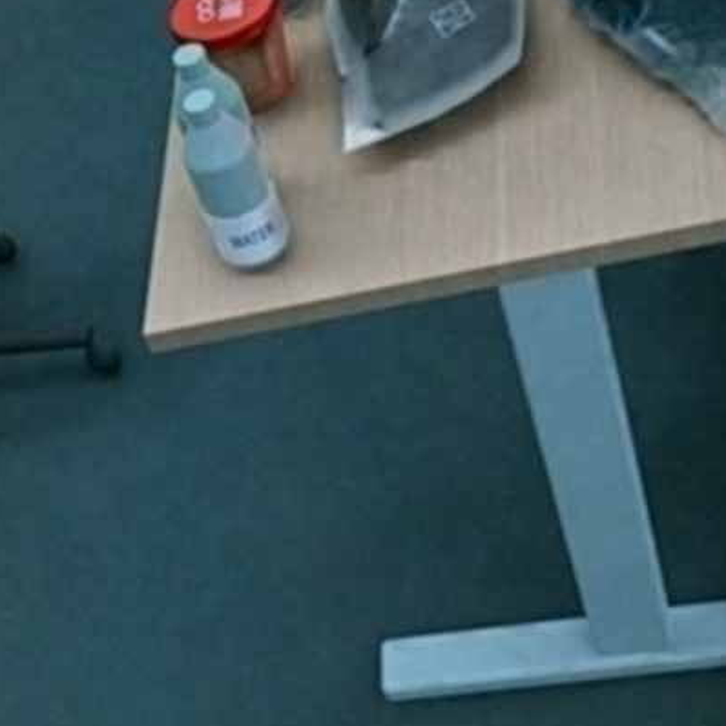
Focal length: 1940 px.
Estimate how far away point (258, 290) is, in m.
1.623
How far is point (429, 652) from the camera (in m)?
2.190
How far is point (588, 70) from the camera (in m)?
1.649
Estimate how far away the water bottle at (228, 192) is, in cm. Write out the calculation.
Real size ≈ 6.0 cm
Edges: (200, 204), (269, 177)
Size in the image = √((269 - 200)² + (204 - 177)²) = 74 px
Depth = focal length × real size / size in the image = 1940 × 6.0 / 74 = 157.3 cm
